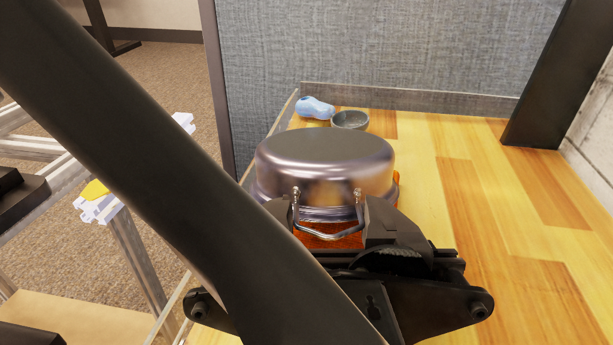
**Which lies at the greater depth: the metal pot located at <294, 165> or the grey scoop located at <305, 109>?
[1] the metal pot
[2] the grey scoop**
2

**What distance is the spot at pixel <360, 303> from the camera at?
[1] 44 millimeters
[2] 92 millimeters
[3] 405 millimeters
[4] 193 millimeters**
2

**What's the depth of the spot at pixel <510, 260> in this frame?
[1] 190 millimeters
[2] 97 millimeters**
1

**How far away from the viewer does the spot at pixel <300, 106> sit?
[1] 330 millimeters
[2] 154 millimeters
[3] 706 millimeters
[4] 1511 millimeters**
1

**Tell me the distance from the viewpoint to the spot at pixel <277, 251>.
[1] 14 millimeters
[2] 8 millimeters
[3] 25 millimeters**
3

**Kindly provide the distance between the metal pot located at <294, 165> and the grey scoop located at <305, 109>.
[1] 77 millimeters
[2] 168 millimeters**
2

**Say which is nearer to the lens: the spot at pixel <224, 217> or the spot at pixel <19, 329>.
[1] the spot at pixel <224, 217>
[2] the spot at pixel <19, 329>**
1

